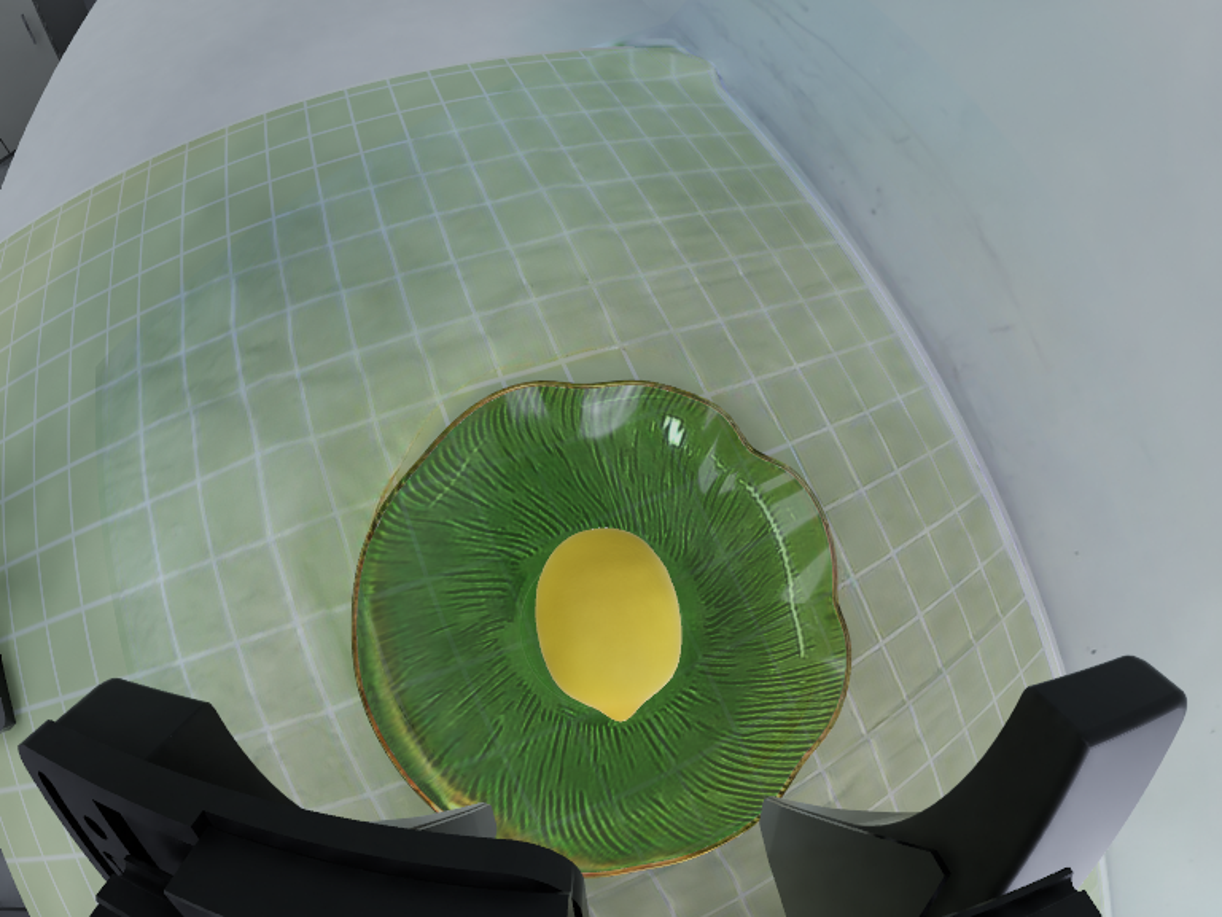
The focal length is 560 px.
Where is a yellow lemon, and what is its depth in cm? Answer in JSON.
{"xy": [584, 632], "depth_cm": 20.6}
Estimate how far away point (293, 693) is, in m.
0.23
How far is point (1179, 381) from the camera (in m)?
0.19
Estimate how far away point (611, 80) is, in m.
0.41
